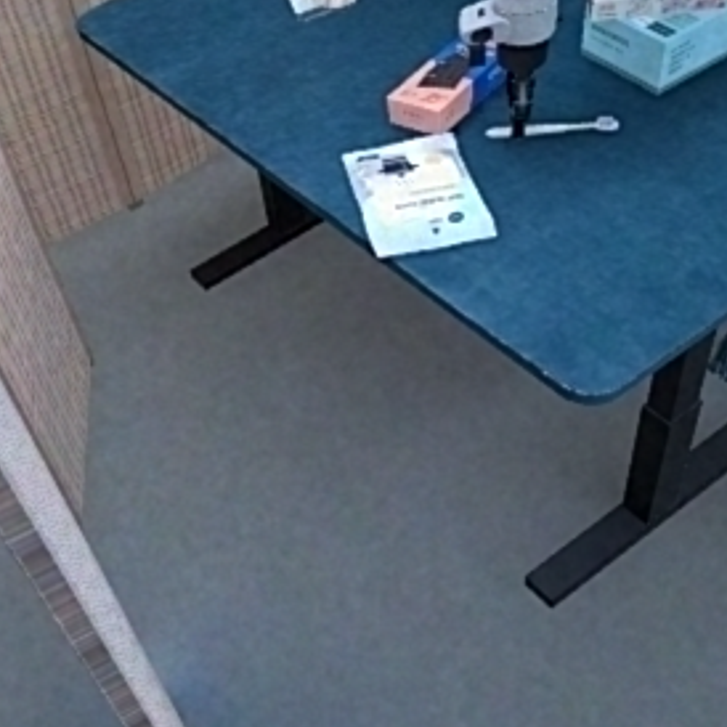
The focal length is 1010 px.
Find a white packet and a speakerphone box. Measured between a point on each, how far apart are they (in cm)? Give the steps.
White packet: at (396, 195), depth: about 149.6 cm
Speakerphone box: at (704, 33), depth: about 153.3 cm
Gap across the image: about 53.8 cm
Depth gap = 153.3 - 149.6 = 3.7 cm
Straight-line distance = sqrt(gap across the image^2 + depth gap^2) = sqrt(53.8^2 + 3.7^2) = 53.9 cm
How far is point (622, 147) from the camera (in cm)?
150.3
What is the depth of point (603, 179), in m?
1.464
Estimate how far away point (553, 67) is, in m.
1.664
